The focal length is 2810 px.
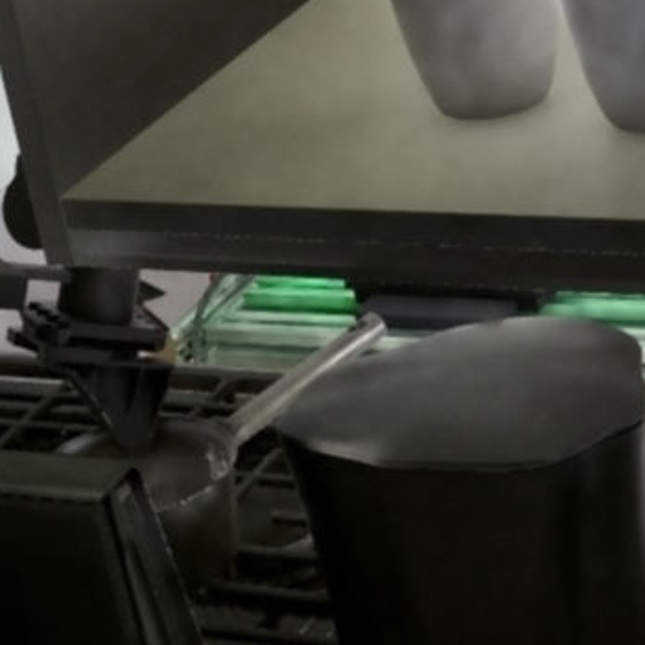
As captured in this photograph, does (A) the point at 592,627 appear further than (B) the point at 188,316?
No

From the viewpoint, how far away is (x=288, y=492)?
7.165 feet

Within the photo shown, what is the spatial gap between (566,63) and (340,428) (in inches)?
9.68

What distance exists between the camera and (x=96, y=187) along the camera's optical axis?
142.0 centimetres

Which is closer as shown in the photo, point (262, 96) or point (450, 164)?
point (450, 164)

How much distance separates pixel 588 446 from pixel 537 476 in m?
0.035

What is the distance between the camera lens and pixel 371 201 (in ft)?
4.382

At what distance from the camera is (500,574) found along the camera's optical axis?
152.2 cm

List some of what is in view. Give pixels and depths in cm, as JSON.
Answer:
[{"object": "black coffee maker", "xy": [483, 496], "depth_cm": 150.2}]

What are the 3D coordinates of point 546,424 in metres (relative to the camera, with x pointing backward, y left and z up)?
(-1.519, -0.121, -0.055)

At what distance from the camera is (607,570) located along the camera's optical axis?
5.095ft

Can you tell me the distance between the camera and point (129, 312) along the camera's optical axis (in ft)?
6.708

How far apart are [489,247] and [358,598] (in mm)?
341

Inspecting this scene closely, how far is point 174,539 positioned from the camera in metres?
1.961

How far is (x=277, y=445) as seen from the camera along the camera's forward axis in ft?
7.495

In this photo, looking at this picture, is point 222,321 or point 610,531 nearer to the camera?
point 610,531

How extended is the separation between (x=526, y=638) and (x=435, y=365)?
17.2 cm

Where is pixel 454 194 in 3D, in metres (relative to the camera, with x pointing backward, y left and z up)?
(-1.325, -0.062, 0.060)
